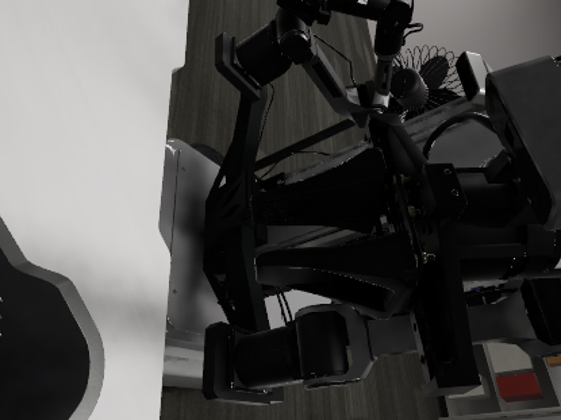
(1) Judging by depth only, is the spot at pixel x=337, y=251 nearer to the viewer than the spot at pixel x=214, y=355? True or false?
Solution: true
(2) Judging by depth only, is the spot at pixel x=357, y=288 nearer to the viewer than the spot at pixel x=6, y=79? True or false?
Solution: true
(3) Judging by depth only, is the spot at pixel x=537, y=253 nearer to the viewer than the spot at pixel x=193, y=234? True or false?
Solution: true
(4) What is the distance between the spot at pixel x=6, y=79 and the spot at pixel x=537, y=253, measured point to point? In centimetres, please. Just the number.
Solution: 54.1
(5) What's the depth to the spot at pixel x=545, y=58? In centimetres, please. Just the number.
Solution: 16.2
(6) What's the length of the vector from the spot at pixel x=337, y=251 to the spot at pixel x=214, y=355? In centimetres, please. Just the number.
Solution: 41.0
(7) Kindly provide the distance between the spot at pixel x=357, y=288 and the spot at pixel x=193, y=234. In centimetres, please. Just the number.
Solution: 71.5
